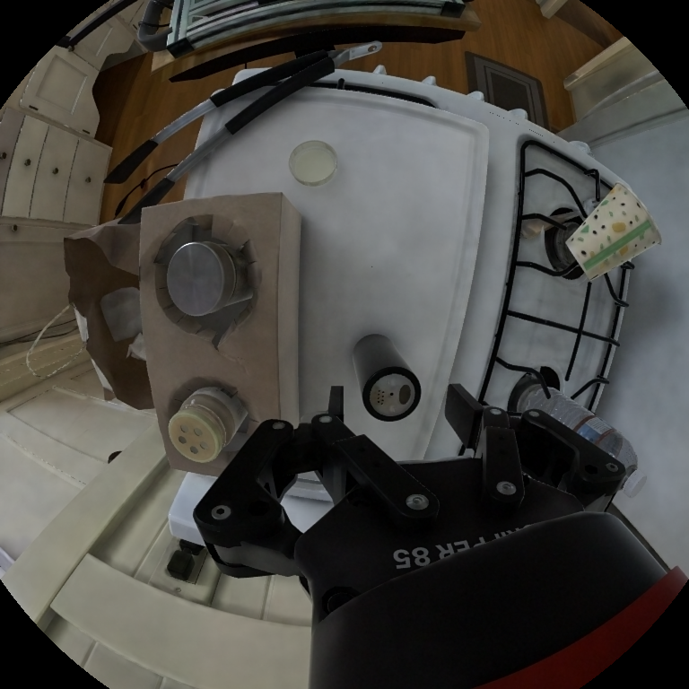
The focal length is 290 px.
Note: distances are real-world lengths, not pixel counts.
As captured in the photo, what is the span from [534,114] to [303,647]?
6.688 feet

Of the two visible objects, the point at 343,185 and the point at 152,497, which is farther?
the point at 152,497

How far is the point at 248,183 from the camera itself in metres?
0.222

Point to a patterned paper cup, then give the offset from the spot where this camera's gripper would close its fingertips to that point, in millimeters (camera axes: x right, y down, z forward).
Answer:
(604,248), offset (255, -136, 47)

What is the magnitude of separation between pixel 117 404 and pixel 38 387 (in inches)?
18.52

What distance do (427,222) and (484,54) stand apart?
71.09 inches

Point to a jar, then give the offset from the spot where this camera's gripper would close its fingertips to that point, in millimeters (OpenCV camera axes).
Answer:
(235, 414), offset (-108, 20, 30)

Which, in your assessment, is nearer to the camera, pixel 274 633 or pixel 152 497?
pixel 274 633

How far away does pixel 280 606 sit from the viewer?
0.220 m

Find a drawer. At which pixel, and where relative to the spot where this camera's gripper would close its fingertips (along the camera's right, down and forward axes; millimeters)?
(77, 190), offset (-1344, -788, 662)

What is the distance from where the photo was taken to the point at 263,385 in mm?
188

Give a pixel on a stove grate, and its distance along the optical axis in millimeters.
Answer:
(553, 274), 255 millimeters

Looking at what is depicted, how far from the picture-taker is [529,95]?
0.925 meters

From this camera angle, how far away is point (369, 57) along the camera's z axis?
36.04 inches

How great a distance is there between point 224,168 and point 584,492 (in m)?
0.325

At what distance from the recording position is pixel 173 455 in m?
0.203

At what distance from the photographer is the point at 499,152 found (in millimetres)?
246

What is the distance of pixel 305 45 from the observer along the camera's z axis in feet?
1.052

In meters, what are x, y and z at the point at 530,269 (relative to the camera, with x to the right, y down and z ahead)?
(0.238, -0.096, 0.305)

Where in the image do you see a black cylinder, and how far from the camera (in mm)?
(388, 388), 173 mm

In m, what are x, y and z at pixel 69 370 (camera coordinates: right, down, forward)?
(-1.260, 0.121, 0.884)

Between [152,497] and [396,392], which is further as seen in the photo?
[152,497]
